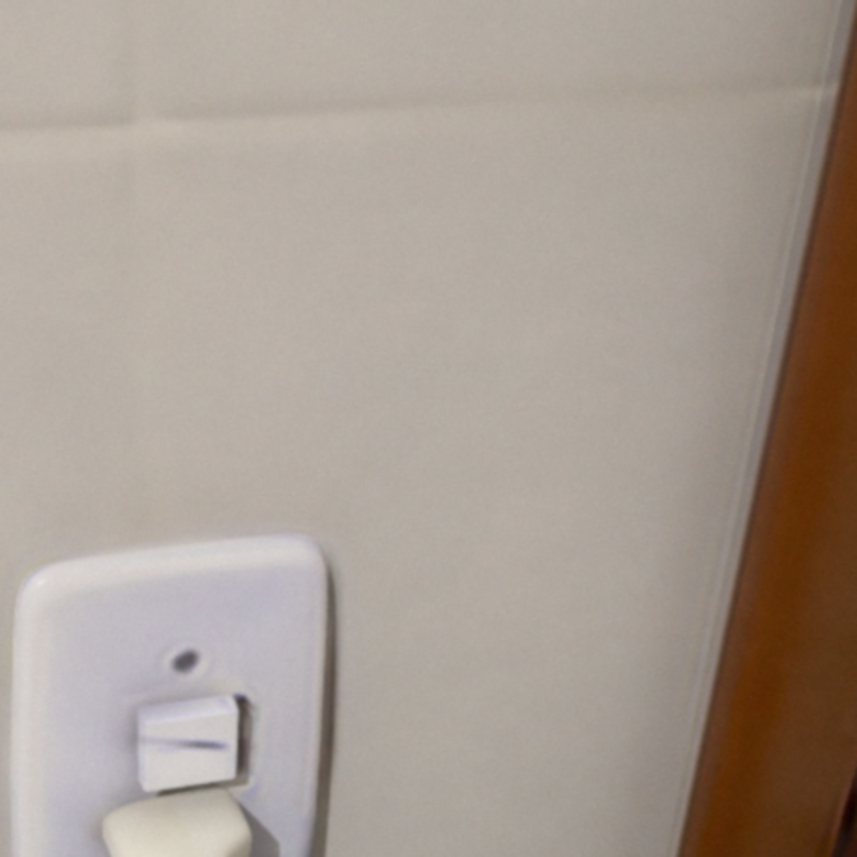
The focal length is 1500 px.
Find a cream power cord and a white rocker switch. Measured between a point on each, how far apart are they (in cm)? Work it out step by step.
Cream power cord: at (178, 831), depth ≈ 36.9 cm
White rocker switch: at (180, 743), depth ≈ 36.7 cm
Gap across the image ≈ 2.2 cm
Depth gap = 36.9 - 36.7 = 0.2 cm
Straight-line distance = √(gap across the image² + depth gap²) = √(2.2² + 0.2²) = 2.2 cm
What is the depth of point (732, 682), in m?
0.423
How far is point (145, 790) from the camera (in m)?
0.372
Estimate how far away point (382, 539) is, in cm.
37.5
